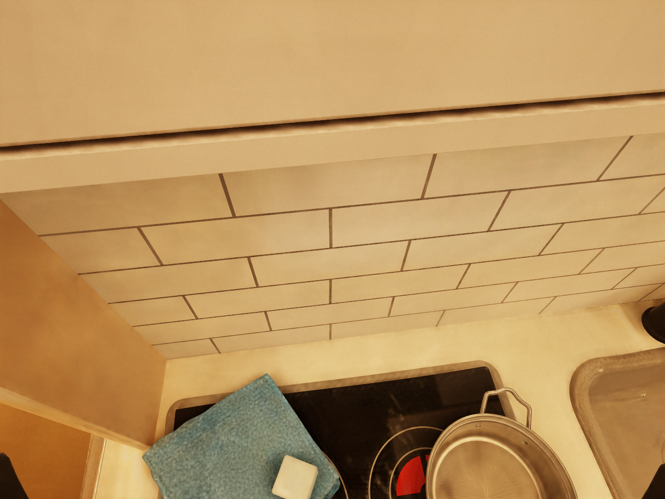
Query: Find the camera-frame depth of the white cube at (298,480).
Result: roughly 26.9 centimeters
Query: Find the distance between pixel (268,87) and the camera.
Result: roughly 7.1 centimeters
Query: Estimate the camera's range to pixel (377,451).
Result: roughly 30.7 centimeters
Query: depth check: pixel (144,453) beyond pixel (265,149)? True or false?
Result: true
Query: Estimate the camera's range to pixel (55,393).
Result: roughly 20.6 centimeters
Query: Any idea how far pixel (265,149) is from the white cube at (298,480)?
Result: roughly 25.6 centimeters
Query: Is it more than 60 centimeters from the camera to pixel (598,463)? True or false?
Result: false
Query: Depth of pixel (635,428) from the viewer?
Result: roughly 38.0 centimeters
